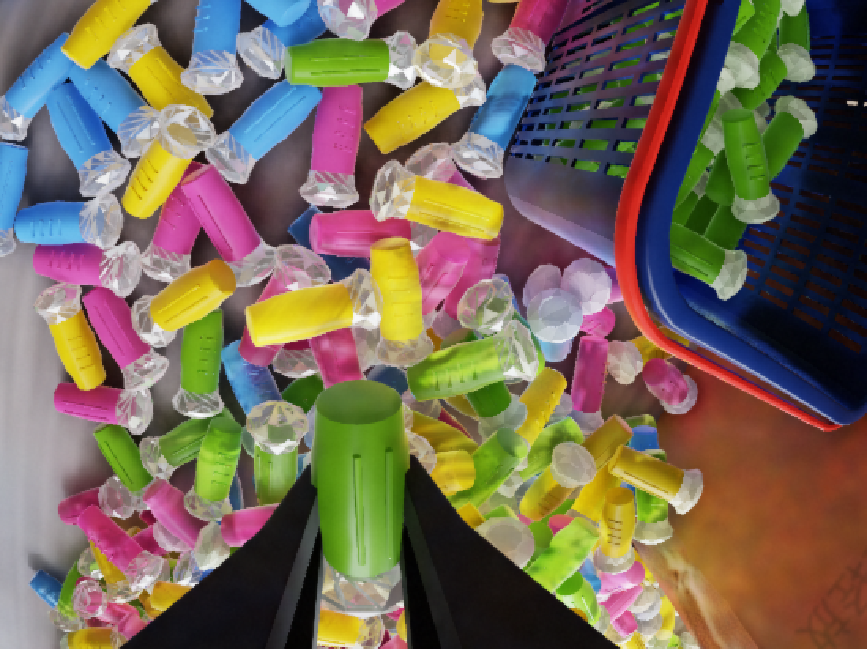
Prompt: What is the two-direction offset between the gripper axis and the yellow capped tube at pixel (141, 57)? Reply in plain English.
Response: Translate 0.092 m to the left and 0.102 m up.

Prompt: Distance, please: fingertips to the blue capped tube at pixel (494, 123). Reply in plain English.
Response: Around 0.165 m to the blue capped tube at pixel (494, 123).

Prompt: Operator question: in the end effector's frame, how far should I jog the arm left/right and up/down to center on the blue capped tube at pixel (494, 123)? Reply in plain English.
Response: To center the blue capped tube at pixel (494, 123) on the tool axis, the gripper moves 0.057 m to the right and 0.068 m up.

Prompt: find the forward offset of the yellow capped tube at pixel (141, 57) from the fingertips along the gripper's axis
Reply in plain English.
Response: Roughly 0.127 m ahead of the tips.

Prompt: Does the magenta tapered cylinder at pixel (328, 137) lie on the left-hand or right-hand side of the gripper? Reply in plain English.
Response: My answer: left.

